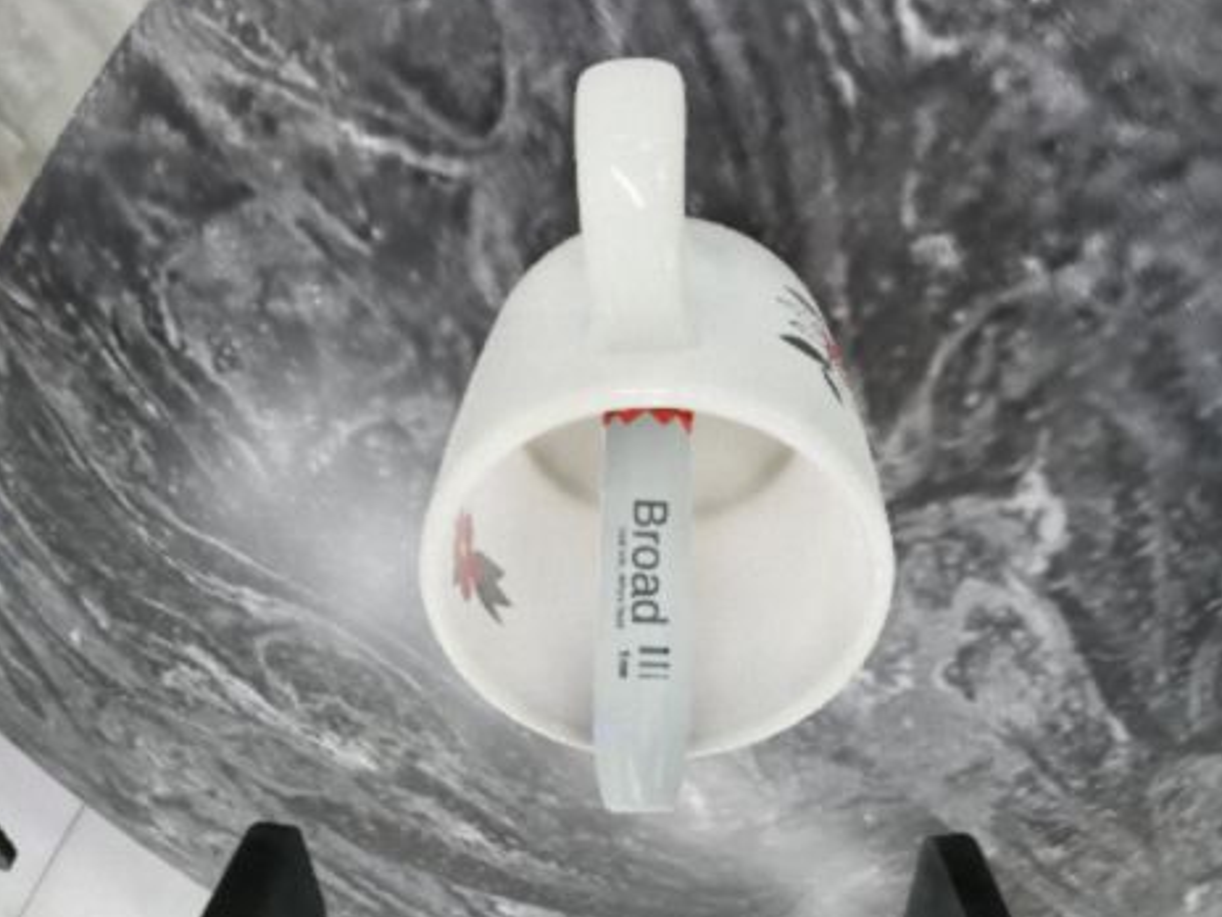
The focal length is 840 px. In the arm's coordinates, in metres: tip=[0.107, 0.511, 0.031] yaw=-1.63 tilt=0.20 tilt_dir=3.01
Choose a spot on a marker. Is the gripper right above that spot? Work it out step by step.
Marker: at (641, 483)
Going straight down, the gripper lands at: (628, 595)
Gap right in the image ≈ 0.002 m
Gap up in the image ≈ 0.015 m
Image right, in the arm's axes = (cos(yaw), sin(yaw)) = (cos(-1.63), sin(-1.63)) = (-0.059, -0.998)
Image up, in the arm's axes = (-sin(yaw), cos(yaw)) = (0.998, -0.059)
Move = gap right * image right + gap up * image up = 0.002 * (-0.059, -0.998) + 0.015 * (0.998, -0.059) = (0.015, -0.003) m
Target = tip + move = (0.107, 0.511) + (0.015, -0.003) = (0.122, 0.508) m
Distance to move = sqrt(0.015^2 + (-0.003)^2) = 0.015 m
Lined up (within 0.02 m)? 0.015 < 0.02, so yes
